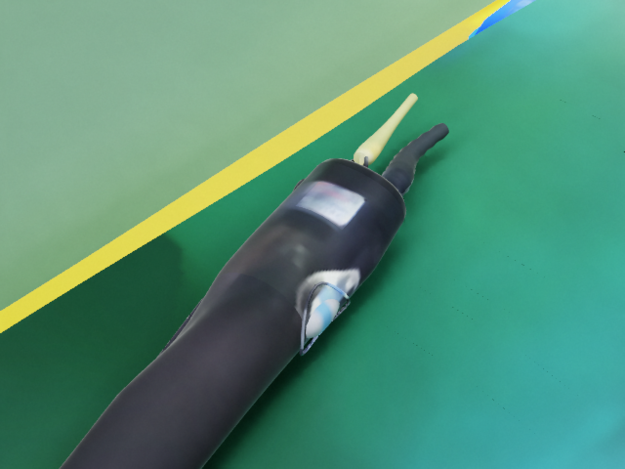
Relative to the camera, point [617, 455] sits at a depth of 48.9 cm.
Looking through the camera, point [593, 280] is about 55.2 cm away.
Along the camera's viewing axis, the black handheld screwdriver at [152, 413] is 45.9 cm out.
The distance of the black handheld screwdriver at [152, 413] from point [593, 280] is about 19.4 cm.
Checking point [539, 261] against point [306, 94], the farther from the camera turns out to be point [306, 94].
